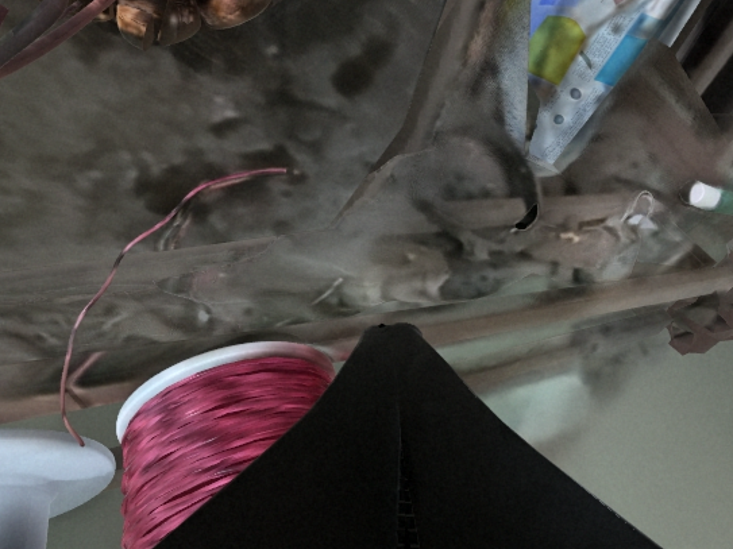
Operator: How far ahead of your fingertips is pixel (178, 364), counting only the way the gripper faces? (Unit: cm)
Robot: around 14 cm
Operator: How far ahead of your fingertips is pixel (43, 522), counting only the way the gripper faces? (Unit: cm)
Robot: around 11 cm
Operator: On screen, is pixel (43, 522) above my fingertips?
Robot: no
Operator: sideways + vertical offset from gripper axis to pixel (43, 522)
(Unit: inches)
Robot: 8 in to the left; 8 in down
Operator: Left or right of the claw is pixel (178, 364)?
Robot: left
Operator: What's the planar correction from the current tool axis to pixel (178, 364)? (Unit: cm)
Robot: 12 cm to the left; 12 cm down
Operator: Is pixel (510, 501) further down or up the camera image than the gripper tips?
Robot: down
